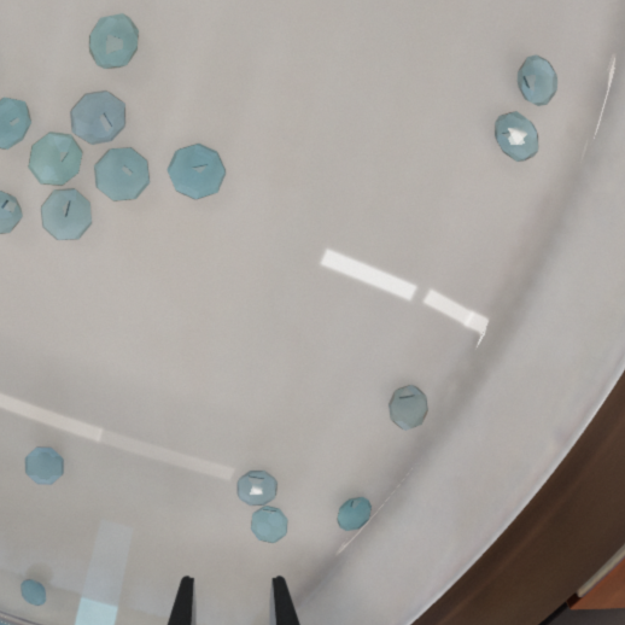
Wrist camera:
Query: depth from camera for the blue clear bead at 118,30
Give it in millimeters. Tell me briefly.
Result: It's roughly 71 millimeters from the lens.
Query: depth from camera for the point at 544,126
Give it in millimeters. Tell me briefly.
Result: Roughly 99 millimeters.
Query: How far is the point at 39,1 from where the picture was taken, in millimeters? Tell me briefly.
Result: Its depth is about 72 millimeters.
Query: Need depth of the point at 442,87 from the camera. Give it in millimeters. Tell me briefly.
Result: Looks like 93 millimeters.
Query: what depth is the point at 568,409 at
Give it in millimeters. Tell me briefly.
Result: 97 millimeters.
Query: Tell me the distance from the viewpoint to the point at 414,269. Give it in millimeters. Tell me briefly.
Result: The point at 414,269 sits about 108 millimeters away.
Query: From where this photo was taken, how far away is the point at 92,320, in millimeters? Tell me briefly.
Result: Around 101 millimeters.
